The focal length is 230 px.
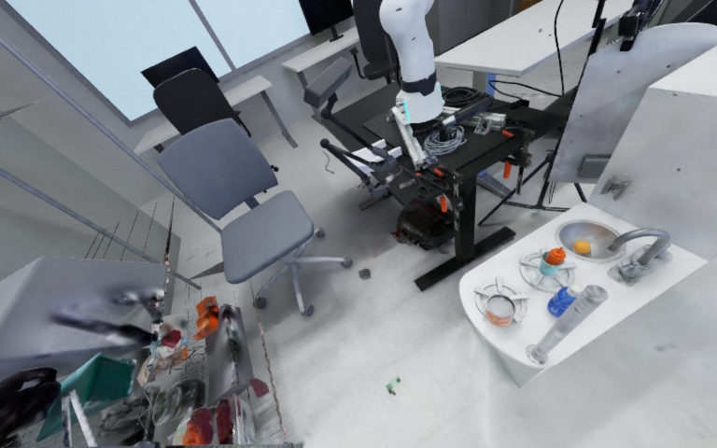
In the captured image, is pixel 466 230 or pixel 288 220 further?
pixel 288 220

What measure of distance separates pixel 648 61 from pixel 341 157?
2.910 feet

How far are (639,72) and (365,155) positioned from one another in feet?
2.716

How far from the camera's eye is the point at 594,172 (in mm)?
886

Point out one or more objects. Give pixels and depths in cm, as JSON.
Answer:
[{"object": "black cylinder", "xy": [485, 103], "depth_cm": 77.6}, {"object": "faucet", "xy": [655, 248], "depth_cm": 57.3}, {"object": "coiled grey cable", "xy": [450, 148], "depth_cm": 77.7}, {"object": "office chair", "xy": [225, 179], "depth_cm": 125.6}]

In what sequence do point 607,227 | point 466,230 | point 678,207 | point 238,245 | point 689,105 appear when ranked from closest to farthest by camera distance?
point 689,105
point 678,207
point 607,227
point 466,230
point 238,245

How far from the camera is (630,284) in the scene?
2.002 ft

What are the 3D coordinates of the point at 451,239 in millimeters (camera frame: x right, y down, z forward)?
(548, 91, 1373)

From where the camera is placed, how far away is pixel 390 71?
7.539 ft

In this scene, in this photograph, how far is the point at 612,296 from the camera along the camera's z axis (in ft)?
2.022

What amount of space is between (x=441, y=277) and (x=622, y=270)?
26.70 inches

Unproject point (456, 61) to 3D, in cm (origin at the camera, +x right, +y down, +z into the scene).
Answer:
(51.4, -85.1, 121.7)

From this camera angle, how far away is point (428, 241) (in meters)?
1.356

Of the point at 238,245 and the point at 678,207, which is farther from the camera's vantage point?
the point at 238,245

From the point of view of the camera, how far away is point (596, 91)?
2.402ft

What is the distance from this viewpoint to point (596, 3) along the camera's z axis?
1.158m

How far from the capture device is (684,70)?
539mm

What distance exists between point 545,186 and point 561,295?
829 millimetres
